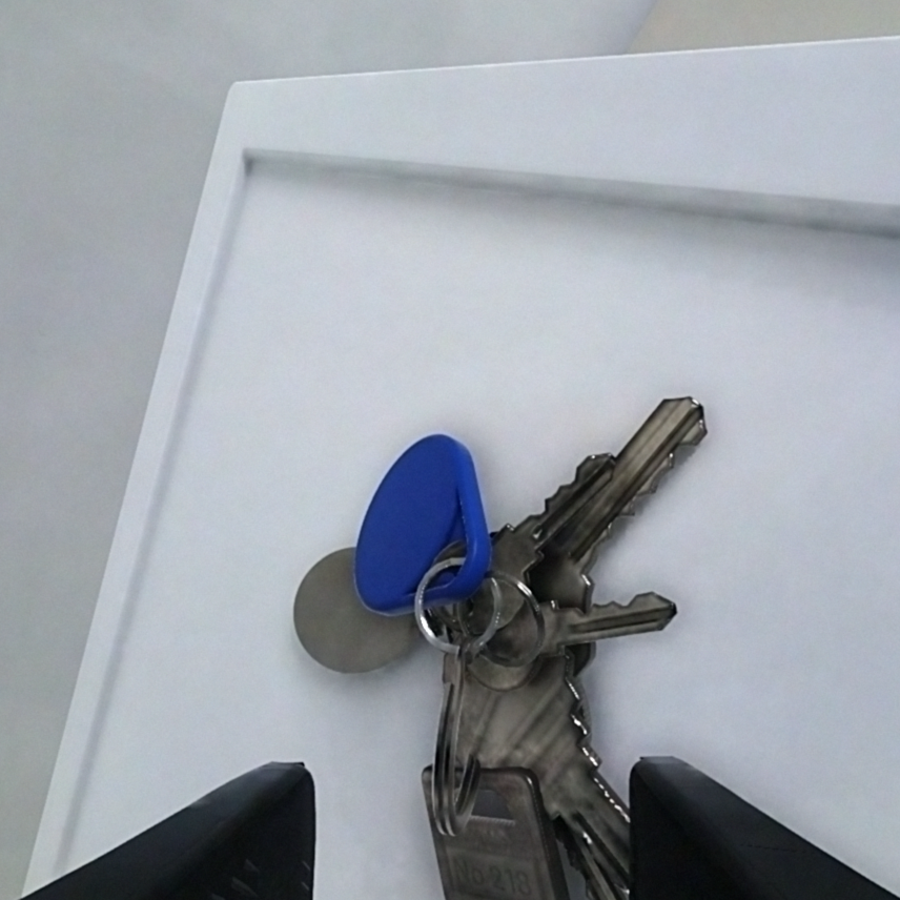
the spot at (513,764) horizontal offset from tool tip (centimetres; positive means right) = 0.5
measured fingertip distance to the keys near (497,736) (centimetres) = 2.0
the spot at (769,259) L-R distance from jaws (centimetres; count right as positive) = 3.7
depth of the spot at (513,764) (centimetres) = 8.3
the spot at (769,259) vertical alignment error from the gripper's centerline, hand camera (centimetres; count down as positive) = -6.8
